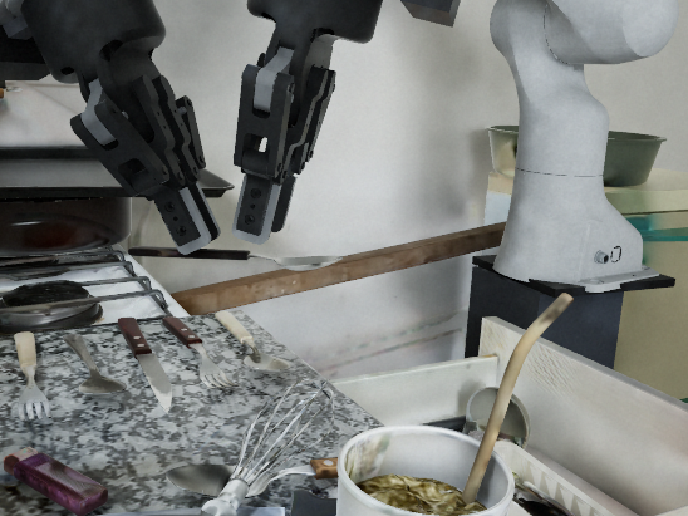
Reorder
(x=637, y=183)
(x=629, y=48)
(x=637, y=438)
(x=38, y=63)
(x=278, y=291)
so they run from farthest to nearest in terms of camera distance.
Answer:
1. (x=637, y=183)
2. (x=278, y=291)
3. (x=629, y=48)
4. (x=637, y=438)
5. (x=38, y=63)

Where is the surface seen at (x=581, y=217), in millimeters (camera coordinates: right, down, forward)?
(298, -51, 928)

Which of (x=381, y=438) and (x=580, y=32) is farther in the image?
(x=580, y=32)

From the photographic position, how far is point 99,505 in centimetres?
41.5

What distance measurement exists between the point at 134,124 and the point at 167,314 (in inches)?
15.39

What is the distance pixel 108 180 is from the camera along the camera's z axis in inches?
39.99

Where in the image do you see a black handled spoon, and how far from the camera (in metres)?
(206,254), 0.448 metres

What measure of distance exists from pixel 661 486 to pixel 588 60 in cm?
49.1

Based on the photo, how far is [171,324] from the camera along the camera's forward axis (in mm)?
694

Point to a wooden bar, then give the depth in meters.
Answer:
[299,280], 1.105 meters

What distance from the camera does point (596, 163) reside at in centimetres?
93.0

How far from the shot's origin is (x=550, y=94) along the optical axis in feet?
3.035

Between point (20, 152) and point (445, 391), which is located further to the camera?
point (20, 152)

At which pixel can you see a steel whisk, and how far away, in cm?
(221, 514), 38.3 cm

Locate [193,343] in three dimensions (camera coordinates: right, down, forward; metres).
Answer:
(-0.135, 0.076, 0.647)

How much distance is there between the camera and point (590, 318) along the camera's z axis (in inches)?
38.02

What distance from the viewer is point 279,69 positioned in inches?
14.41

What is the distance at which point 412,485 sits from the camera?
1.128 feet

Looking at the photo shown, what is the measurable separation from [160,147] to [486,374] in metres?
0.601

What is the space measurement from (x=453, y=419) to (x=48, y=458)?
52.8 centimetres
